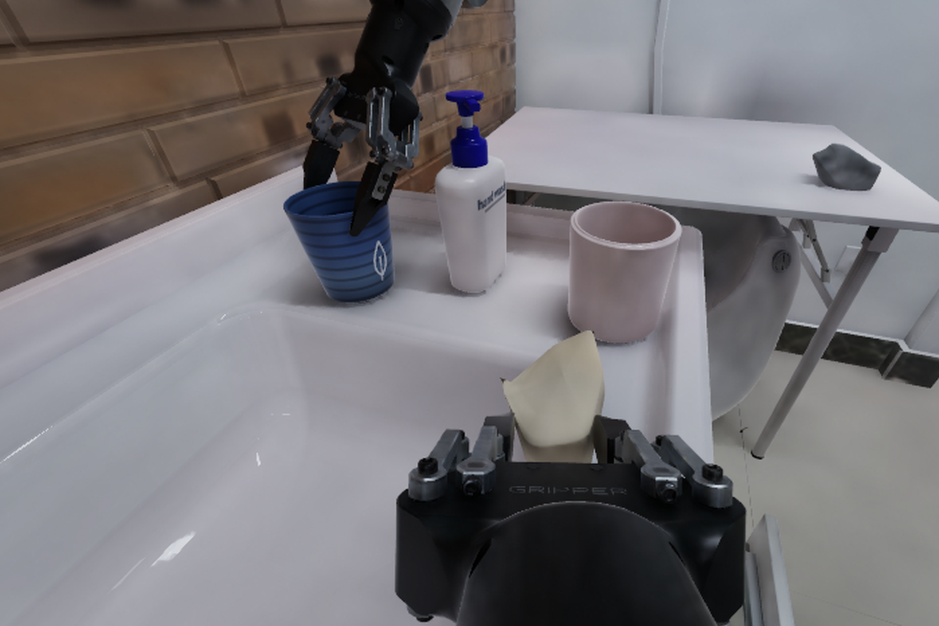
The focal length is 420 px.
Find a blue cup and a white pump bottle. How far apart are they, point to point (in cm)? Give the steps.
Blue cup: pixel (345, 267), depth: about 35.3 cm
White pump bottle: pixel (465, 190), depth: about 33.0 cm
Gap in the image plane: about 12.1 cm
Depth gap = 35.3 - 33.0 = 2.3 cm
Total distance = sqrt(gap in the image plane^2 + depth gap^2) = sqrt(12.1^2 + 2.3^2) = 12.3 cm
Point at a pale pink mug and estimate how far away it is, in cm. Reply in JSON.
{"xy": [636, 270], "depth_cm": 29.4}
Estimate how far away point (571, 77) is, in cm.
119.5
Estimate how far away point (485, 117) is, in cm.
108.8
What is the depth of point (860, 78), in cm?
101.3
